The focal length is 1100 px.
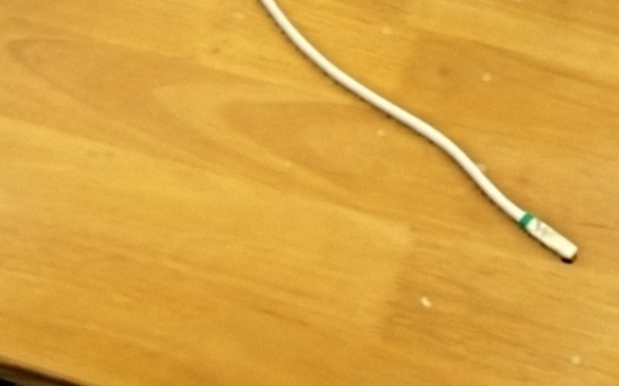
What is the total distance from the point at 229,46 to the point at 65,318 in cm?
21.0

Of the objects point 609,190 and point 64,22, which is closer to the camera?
point 609,190

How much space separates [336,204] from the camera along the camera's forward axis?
2.022 feet

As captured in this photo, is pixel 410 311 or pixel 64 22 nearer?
pixel 410 311

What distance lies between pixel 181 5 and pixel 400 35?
0.467 feet

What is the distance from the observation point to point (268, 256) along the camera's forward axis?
59.5cm

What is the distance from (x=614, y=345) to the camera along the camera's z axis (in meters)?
0.558

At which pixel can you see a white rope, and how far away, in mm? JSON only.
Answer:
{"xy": [548, 234], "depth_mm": 594}

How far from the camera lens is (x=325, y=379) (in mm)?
549

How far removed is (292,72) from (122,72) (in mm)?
103

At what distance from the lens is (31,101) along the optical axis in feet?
2.183

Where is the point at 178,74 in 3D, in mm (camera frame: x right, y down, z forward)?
(-79, -72, 678)

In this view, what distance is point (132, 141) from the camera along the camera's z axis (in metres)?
0.646

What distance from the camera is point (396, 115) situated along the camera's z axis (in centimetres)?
65.0

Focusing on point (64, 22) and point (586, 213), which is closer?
point (586, 213)

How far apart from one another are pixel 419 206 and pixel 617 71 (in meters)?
0.168

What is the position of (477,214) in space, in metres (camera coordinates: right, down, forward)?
(0.094, 0.012, 0.611)

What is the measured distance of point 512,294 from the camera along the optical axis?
0.578 m
